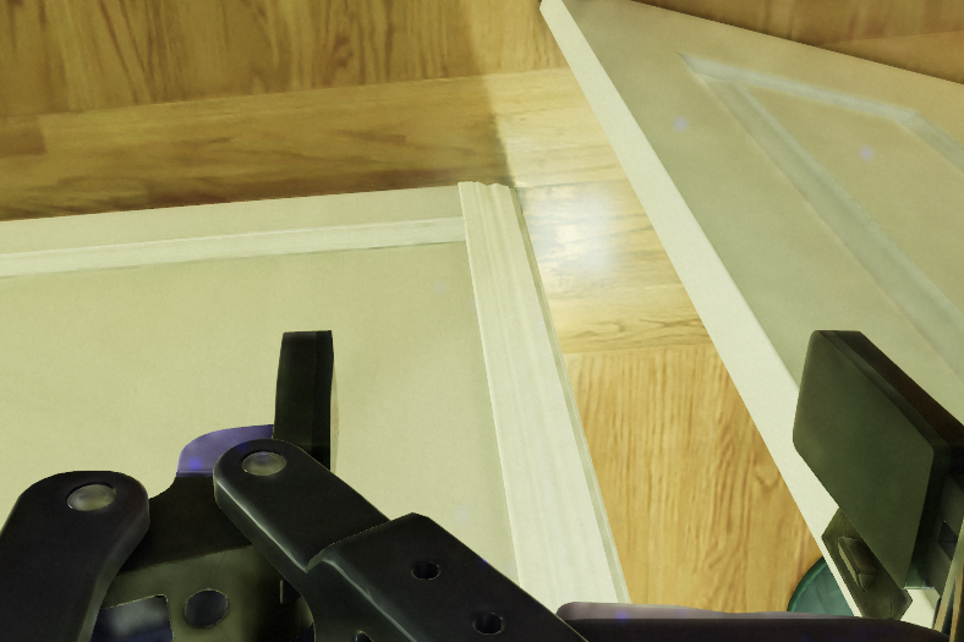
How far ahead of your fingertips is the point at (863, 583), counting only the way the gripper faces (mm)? approx. 159 mm
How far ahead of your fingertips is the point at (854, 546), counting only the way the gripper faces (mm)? approx. 171 mm
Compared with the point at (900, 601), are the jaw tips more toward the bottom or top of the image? top
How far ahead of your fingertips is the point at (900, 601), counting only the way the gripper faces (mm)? approx. 142 mm
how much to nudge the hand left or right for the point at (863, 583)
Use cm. right by 15.6 cm
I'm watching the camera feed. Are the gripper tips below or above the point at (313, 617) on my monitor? above
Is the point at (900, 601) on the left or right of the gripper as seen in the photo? right
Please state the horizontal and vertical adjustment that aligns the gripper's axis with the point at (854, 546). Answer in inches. right by 6.2 in; down by 6.4 in
